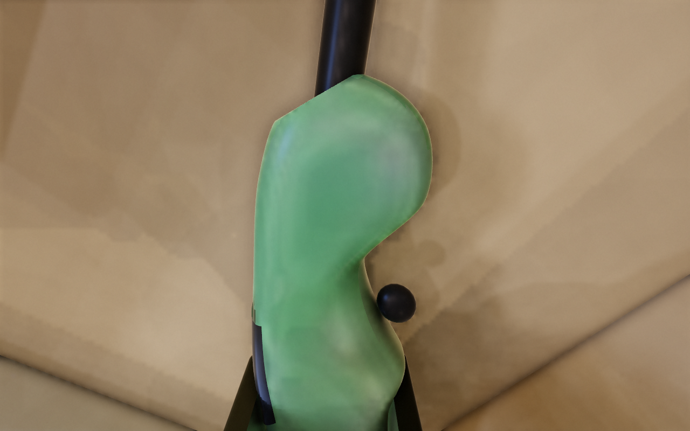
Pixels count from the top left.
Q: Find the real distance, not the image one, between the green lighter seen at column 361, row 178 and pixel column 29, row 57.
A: 9.7 cm
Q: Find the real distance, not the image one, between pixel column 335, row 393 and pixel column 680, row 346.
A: 12.0 cm
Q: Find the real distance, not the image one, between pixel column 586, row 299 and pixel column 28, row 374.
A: 23.7 cm
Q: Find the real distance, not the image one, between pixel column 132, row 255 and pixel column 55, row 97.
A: 5.4 cm
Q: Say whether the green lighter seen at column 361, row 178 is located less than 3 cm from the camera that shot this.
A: nope
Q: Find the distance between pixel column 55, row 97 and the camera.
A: 9.0 cm
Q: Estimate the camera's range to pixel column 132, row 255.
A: 11.5 cm
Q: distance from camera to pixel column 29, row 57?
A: 8.5 cm
